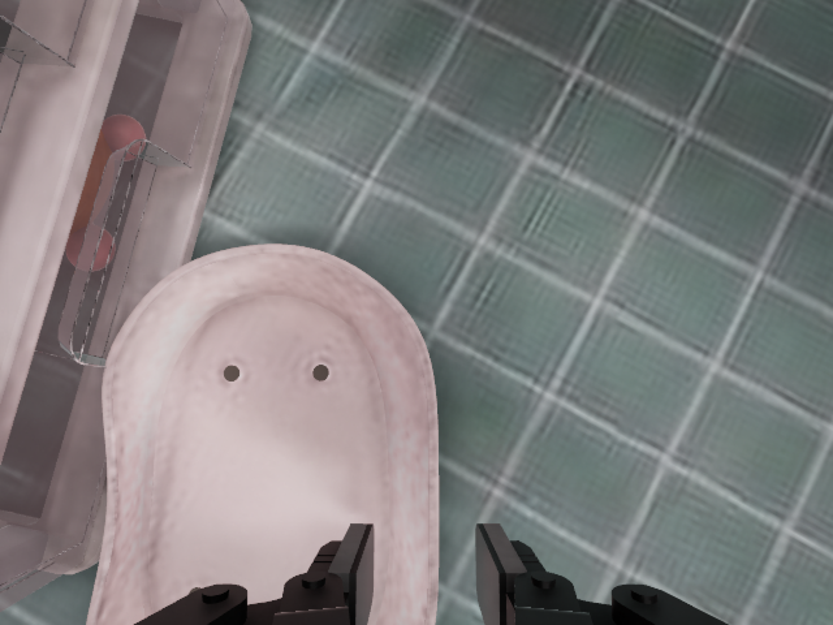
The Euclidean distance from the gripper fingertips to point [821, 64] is 23 cm.
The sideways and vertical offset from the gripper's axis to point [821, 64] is 16 cm right and 17 cm up.
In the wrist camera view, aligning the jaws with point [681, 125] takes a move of 10 cm right and 15 cm up.
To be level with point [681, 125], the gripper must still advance 3 cm.
